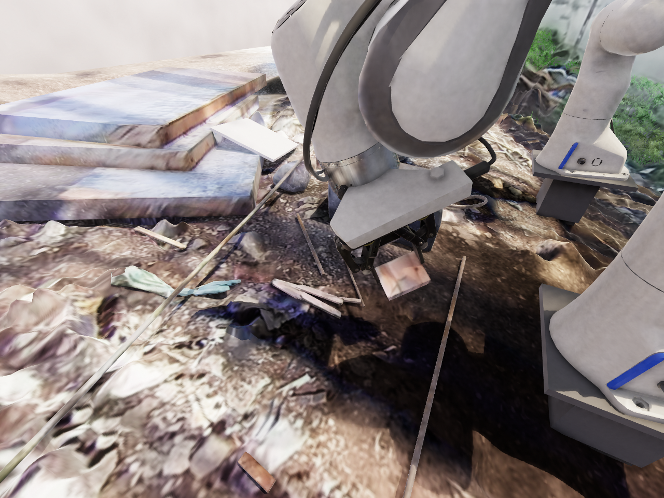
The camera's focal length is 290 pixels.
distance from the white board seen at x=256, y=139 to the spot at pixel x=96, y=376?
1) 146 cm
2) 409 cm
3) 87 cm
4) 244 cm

3

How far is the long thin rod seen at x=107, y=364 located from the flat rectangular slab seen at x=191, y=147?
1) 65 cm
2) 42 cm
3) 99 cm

1

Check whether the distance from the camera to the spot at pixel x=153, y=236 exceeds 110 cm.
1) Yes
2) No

2

